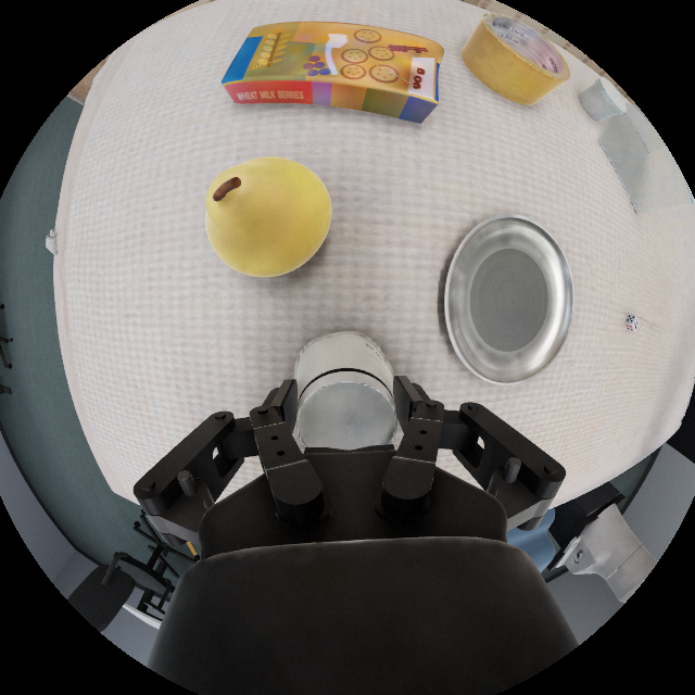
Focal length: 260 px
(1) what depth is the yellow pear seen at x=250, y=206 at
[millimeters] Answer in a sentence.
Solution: Measured from the camera, the yellow pear seen at x=250, y=206 is 91 millimetres away.
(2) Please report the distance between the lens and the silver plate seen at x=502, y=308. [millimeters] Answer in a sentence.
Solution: The image puts the silver plate seen at x=502, y=308 at a depth of 183 millimetres.
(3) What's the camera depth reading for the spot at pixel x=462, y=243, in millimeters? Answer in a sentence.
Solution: The range from the camera to the spot at pixel x=462, y=243 is 158 millimetres.
